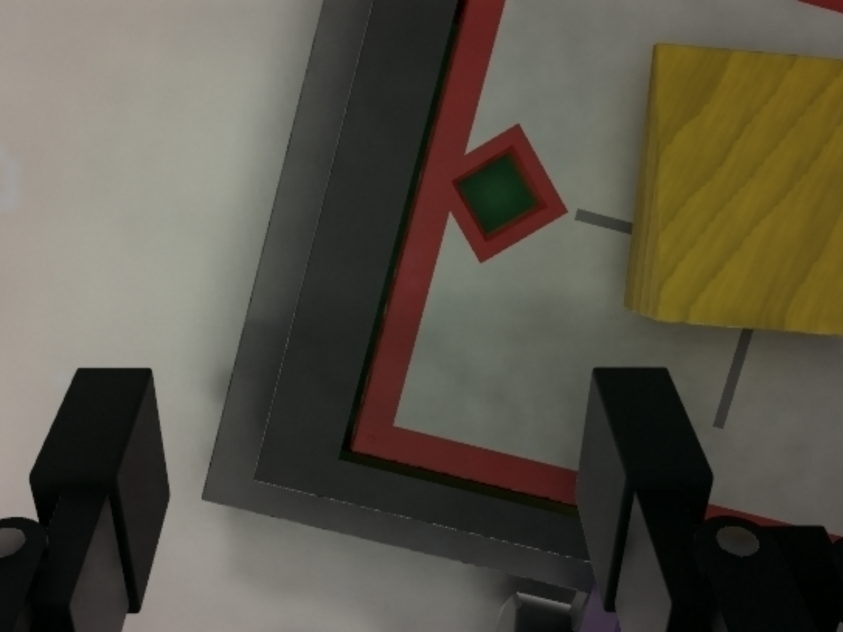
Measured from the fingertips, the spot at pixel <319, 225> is 1.5 inches away.
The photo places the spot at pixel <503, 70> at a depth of 5.3 inches.
